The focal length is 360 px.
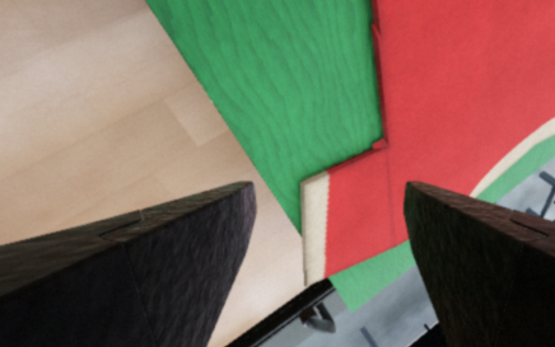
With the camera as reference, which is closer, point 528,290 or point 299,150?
point 528,290

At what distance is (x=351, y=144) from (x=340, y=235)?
0.067 meters

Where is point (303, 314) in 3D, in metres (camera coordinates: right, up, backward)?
(0.039, -0.179, -0.463)

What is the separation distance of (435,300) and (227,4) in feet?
0.331

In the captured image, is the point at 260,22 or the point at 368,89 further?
the point at 368,89

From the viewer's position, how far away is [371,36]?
140 millimetres

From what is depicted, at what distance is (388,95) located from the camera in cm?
15.9

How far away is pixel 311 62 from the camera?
13.7 centimetres

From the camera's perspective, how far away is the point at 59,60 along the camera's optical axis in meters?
0.201

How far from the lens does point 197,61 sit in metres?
0.119

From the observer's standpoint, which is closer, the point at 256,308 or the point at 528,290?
the point at 528,290

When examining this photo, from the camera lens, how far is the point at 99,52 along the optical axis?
205 millimetres

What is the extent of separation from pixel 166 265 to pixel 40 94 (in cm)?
18.8

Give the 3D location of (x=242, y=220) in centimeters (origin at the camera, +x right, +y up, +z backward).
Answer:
(-0.7, -1.1, -9.1)

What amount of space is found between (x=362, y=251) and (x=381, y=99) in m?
0.122

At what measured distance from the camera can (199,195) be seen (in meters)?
0.083

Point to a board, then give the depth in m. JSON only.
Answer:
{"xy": [284, 70], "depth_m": 0.134}

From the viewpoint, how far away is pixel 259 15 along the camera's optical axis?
11.7 cm
